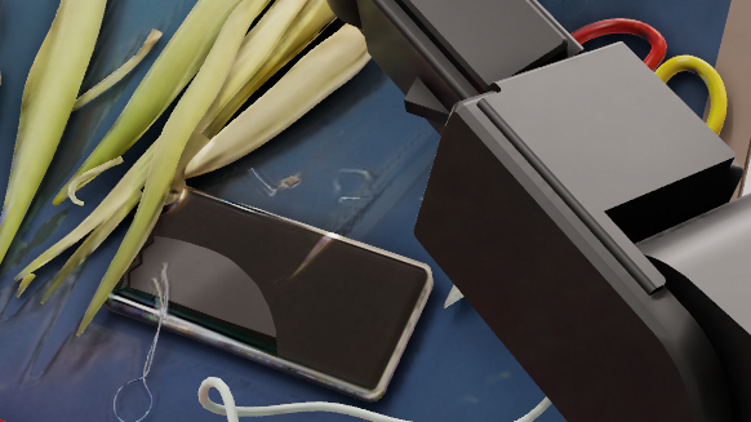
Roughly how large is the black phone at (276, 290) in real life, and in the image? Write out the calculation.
Physical span ~ 16.0 cm
Endpoints: (144, 243), (410, 338)
Apparent span = sqrt((410 - 144)**2 + (338 - 243)**2) = 282 px
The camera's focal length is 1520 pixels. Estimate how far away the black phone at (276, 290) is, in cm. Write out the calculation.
Depth = focal length * physical span / apparent span = 1520 * 16.0 / 282 = 86.2 cm
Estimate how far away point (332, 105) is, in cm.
89.4
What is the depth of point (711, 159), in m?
0.61
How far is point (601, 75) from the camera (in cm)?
63.2
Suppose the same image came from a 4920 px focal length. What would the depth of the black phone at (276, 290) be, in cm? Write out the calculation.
Depth = focal length * physical span / apparent span = 4920 * 16.0 / 282 = 279.1 cm
